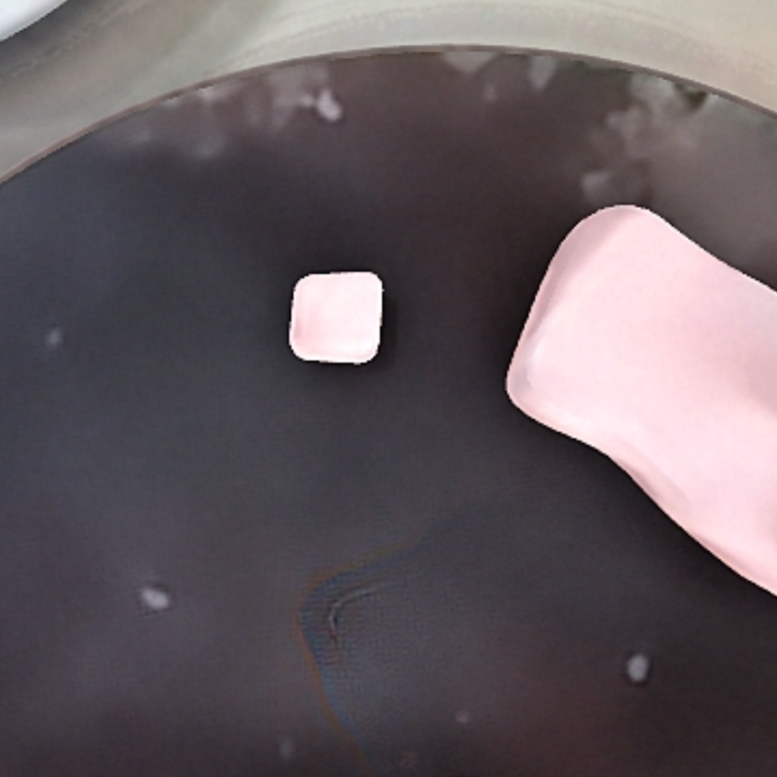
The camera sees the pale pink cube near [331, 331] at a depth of 9.8 cm.
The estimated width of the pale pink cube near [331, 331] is 1.6 cm.
